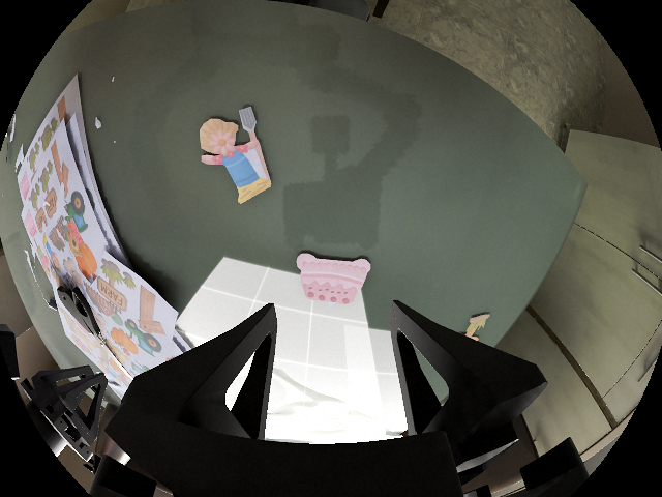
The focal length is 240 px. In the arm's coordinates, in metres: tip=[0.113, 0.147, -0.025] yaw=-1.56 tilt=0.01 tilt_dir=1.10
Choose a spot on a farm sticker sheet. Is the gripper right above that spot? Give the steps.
Farm sticker sheet: at (116, 312)
Spot straight below the gripper: (332, 270)
Gap right in the image ≈ -0.216 m
Gap up in the image ≈ -0.049 m
Image right, in the arm's axes = (cos(yaw), sin(yaw)) = (cos(-1.56), sin(-1.56)) = (0.011, -1.000)
Image up, in the arm's axes = (-sin(yaw), cos(yaw)) = (1.000, 0.011)
Move = gap right × image right + gap up × image up = -0.216 × (0.011, -1.000) + (-0.049) × (1.000, 0.011) = (-0.051, 0.215) m
Goal = tip + move = (0.113, 0.147) + (-0.051, 0.215) = (0.062, 0.362) m
Length of the move = √((-0.051)² + 0.215²) = 0.221 m
Lined up (within 0.02 m)? 0.221 ≥ 0.02, so no
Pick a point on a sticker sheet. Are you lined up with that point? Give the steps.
Sticker sheet: at (72, 194)
Spot straight below the gripper: (332, 270)
Gap right in the image ≈ -0.222 m
Gap up in the image ≈ 0.071 m
Image right, in the arm's axes = (cos(yaw), sin(yaw)) = (cos(-1.56), sin(-1.56)) = (0.011, -1.000)
Image up, in the arm's axes = (-sin(yaw), cos(yaw)) = (1.000, 0.011)
Move = gap right × image right + gap up × image up = -0.222 × (0.011, -1.000) + 0.071 × (1.000, 0.011) = (0.069, 0.223) m
Goal = tip + move = (0.113, 0.147) + (0.069, 0.223) = (0.182, 0.370) m
Length of the move = √(0.069² + 0.223²) = 0.233 m
Lined up (within 0.02 m)? 0.233 ≥ 0.02, so no
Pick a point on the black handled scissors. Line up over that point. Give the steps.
Black handled scissors: at (86, 318)
Spot straight below the gripper: (332, 270)
Gap right in the image ≈ -0.283 m
Gap up in the image ≈ -0.062 m
Image right, in the arm's axes = (cos(yaw), sin(yaw)) = (cos(-1.56), sin(-1.56)) = (0.011, -1.000)
Image up, in the arm's axes = (-sin(yaw), cos(yaw)) = (1.000, 0.011)
Move = gap right × image right + gap up × image up = -0.283 × (0.011, -1.000) + (-0.062) × (1.000, 0.011) = (-0.065, 0.282) m
Goal = tip + move = (0.113, 0.147) + (-0.065, 0.282) = (0.048, 0.429) m
Length of the move = √((-0.065)² + 0.282²) = 0.289 m
Already lined up (within 0.02 m)? 0.289 ≥ 0.02, so no
